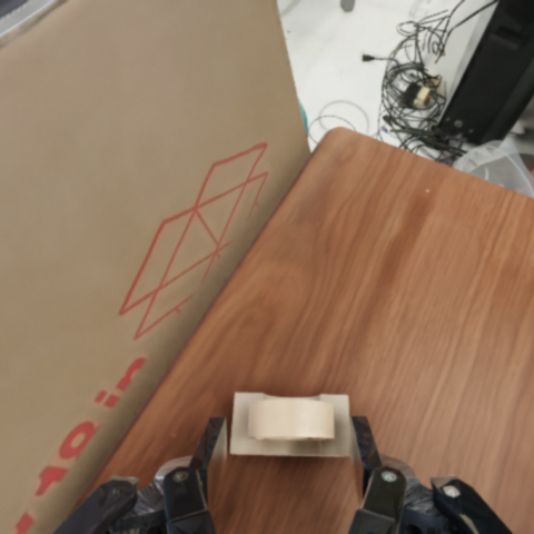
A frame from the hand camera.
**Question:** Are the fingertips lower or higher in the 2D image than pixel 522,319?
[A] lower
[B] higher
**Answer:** [A] lower

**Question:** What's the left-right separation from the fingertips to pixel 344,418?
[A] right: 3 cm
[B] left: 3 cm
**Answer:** [A] right: 3 cm

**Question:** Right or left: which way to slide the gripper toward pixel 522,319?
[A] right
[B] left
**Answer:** [A] right

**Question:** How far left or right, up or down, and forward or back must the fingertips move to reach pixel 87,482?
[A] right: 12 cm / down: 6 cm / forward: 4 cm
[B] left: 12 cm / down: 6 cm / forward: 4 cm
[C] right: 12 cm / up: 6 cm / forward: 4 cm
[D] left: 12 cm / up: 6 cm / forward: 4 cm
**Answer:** [B] left: 12 cm / down: 6 cm / forward: 4 cm

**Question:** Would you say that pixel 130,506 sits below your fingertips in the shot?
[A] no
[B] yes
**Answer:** [B] yes

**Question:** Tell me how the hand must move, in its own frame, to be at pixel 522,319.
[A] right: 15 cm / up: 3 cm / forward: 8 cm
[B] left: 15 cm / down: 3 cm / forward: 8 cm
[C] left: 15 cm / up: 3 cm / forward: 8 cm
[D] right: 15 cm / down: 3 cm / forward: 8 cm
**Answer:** [A] right: 15 cm / up: 3 cm / forward: 8 cm

